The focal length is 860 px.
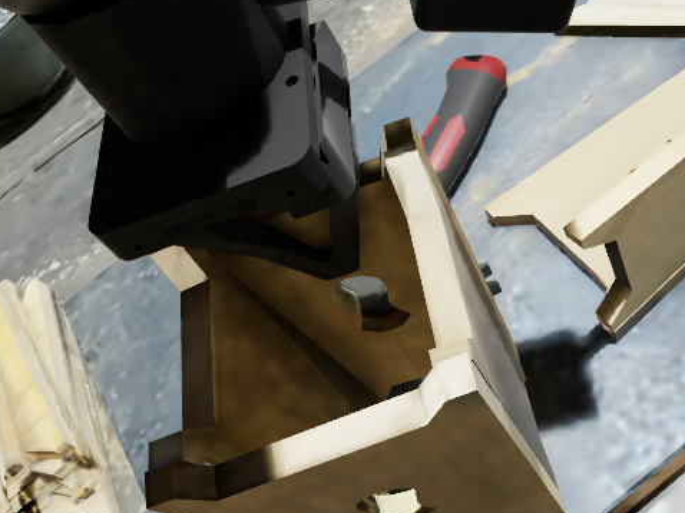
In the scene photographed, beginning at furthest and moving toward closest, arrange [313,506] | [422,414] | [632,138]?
[632,138] > [313,506] > [422,414]

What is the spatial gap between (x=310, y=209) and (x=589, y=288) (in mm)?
223

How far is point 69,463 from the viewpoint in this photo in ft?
1.523

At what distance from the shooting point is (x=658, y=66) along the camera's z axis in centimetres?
46.7

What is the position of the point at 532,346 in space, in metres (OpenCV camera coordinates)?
(0.091, 0.043, 0.411)

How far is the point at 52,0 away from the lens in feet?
0.670

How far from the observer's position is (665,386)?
1.230ft

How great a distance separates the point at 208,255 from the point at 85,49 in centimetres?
11.1

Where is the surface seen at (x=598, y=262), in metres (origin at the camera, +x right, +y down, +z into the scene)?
(0.123, 0.003, 0.408)

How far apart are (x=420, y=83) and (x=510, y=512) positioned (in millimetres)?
294

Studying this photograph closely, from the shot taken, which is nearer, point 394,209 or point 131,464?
point 394,209

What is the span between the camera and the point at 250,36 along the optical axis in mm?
221

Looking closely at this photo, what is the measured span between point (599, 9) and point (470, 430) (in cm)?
33.9

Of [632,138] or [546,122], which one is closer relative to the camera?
[632,138]

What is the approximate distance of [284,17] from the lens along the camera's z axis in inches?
9.69

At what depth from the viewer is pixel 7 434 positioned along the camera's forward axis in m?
0.464

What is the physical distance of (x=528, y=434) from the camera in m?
0.303
